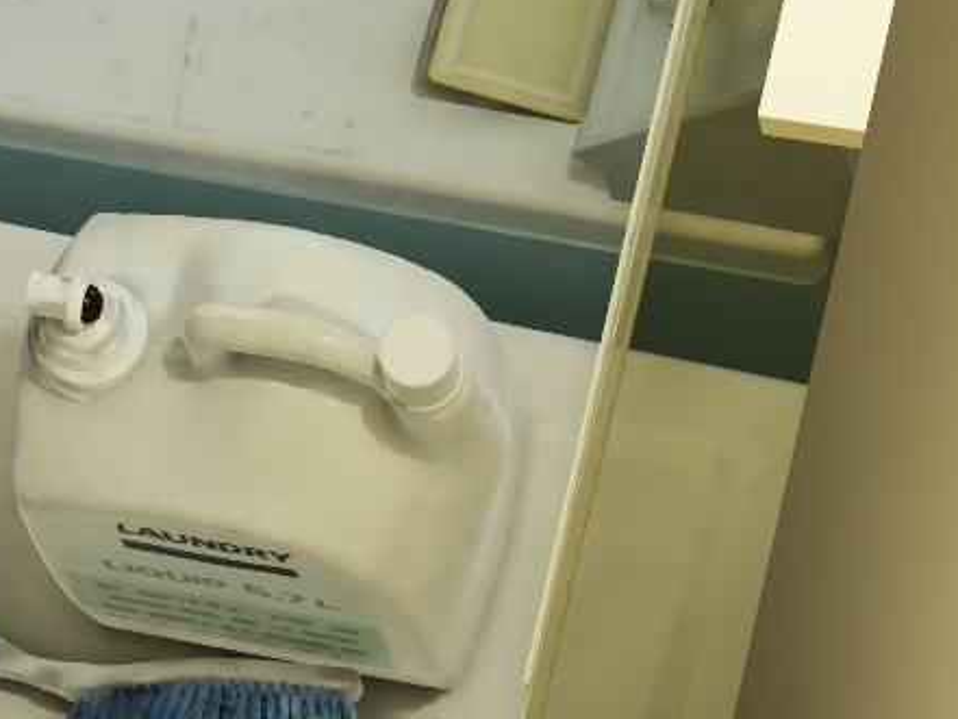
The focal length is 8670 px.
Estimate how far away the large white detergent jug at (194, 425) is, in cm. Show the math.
Real size: about 25.0 cm
Edges: (13, 392), (514, 486)
Apparent size = sqrt((514 - 13)^2 + (486 - 392)^2) = 510 px
Distance = focal length * real size / apparent size = 8670 * 25.0 / 510 = 425.0 cm
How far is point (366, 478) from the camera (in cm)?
412.1
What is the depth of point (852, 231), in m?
2.71
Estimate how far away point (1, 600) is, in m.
4.33
